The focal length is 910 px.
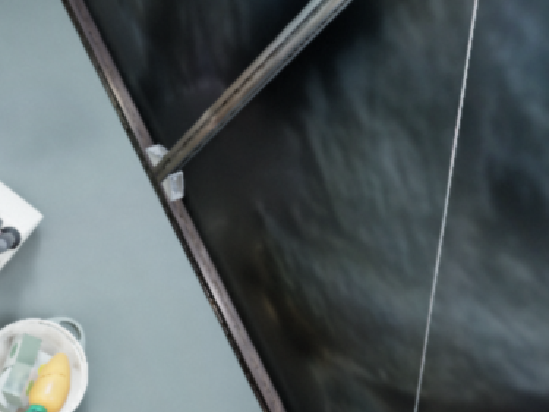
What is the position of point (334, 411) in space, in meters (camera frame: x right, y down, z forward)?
(0.069, 0.237, 1.056)

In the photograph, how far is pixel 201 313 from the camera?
3.744ft

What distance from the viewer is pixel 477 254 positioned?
0.798m

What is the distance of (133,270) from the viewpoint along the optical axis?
111.7 cm

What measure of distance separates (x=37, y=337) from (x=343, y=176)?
0.403 meters

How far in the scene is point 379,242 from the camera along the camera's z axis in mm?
894

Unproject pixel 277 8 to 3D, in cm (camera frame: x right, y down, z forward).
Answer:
(0.2, -19.2, 89.6)

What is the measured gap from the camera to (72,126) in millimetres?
1141

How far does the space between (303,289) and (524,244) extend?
32.3 centimetres

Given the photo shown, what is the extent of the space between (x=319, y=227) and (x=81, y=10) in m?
0.469

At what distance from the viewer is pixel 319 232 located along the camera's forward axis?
96.3 cm

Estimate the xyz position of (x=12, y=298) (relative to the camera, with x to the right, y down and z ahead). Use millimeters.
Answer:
(-304, 107, 1033)

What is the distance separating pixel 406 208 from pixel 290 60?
0.189 metres

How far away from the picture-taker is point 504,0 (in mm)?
693

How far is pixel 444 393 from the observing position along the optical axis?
0.893 metres

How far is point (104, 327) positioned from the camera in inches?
42.31
